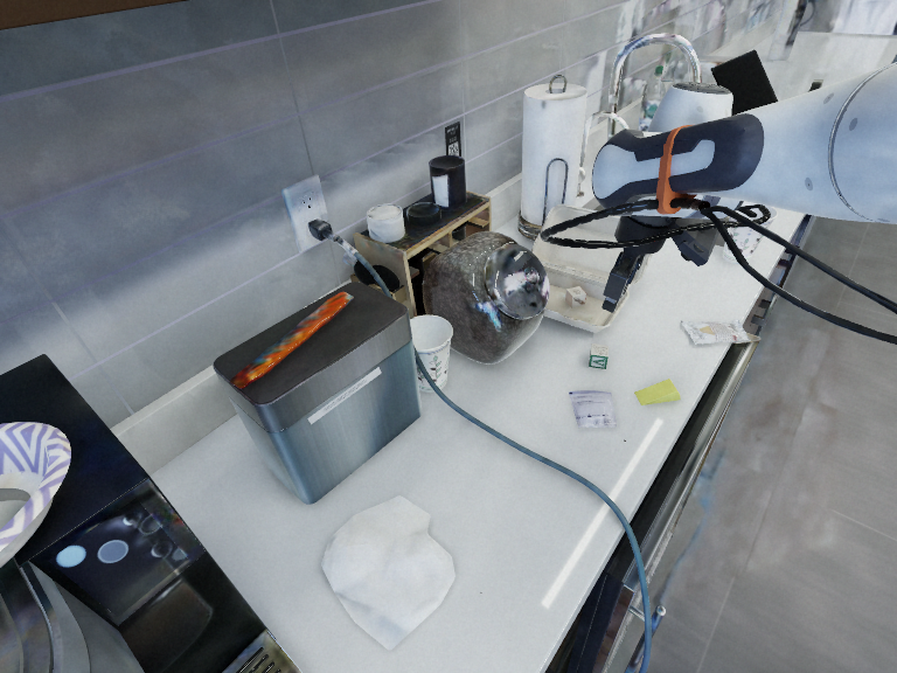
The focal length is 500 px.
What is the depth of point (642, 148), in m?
0.52
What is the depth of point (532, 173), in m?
1.15
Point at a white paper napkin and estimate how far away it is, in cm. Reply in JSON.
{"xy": [375, 589], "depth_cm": 60.7}
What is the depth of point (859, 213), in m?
0.36
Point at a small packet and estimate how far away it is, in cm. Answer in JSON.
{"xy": [593, 402], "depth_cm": 81.4}
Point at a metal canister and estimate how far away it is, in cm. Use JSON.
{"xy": [297, 416], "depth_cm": 60.9}
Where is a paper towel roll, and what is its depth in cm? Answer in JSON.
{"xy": [550, 174], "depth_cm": 113.0}
